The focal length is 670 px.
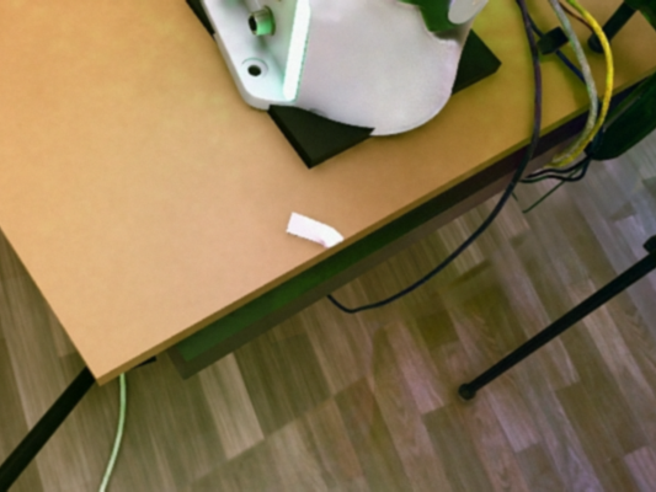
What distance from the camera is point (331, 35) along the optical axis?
0.371 metres

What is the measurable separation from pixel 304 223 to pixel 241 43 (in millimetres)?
126

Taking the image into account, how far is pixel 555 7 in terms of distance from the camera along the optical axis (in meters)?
0.492

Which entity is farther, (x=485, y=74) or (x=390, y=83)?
(x=485, y=74)

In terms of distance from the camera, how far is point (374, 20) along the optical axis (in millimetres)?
360

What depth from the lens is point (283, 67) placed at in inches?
16.42

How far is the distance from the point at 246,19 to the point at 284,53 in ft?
0.166

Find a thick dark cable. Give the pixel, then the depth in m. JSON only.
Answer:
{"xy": [424, 279], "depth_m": 0.637}

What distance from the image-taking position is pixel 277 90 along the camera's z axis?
42.1cm

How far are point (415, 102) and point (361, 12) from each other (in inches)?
3.27

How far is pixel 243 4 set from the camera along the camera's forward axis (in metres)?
0.440

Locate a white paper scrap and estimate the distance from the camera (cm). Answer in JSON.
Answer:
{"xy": [324, 238], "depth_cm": 40.0}

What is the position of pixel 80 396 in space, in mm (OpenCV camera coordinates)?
(-340, 207, 930)

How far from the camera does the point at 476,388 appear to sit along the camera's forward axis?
1.173 meters

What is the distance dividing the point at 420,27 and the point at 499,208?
192mm

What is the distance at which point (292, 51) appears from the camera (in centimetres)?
38.8

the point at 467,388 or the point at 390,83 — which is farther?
the point at 467,388

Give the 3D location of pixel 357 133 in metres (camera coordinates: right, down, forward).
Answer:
(0.019, -0.071, 0.425)

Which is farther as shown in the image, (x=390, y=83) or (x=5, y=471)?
(x=5, y=471)
